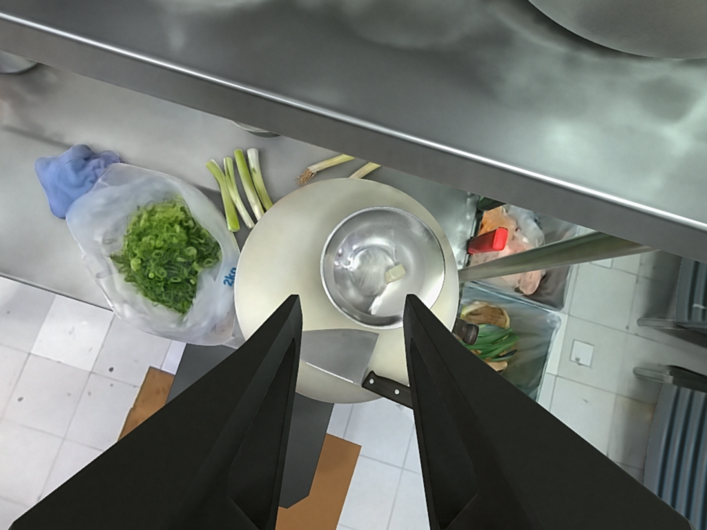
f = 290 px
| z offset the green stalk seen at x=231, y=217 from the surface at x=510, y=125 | 44cm |
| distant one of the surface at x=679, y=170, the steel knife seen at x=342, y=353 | the steel knife seen at x=342, y=353 |
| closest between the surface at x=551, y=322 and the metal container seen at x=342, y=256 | the metal container seen at x=342, y=256 |
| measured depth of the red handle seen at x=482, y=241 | 52cm |
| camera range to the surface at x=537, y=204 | 14cm |
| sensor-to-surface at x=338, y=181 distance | 50cm |
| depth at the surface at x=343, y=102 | 12cm |
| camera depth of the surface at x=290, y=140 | 62cm |
